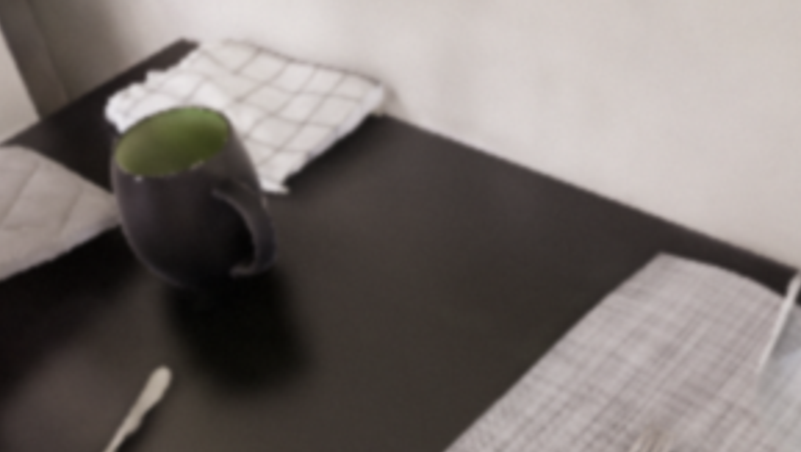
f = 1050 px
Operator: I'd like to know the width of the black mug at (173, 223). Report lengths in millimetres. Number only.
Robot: 101
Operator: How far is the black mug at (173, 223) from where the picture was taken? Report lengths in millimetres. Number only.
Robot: 714
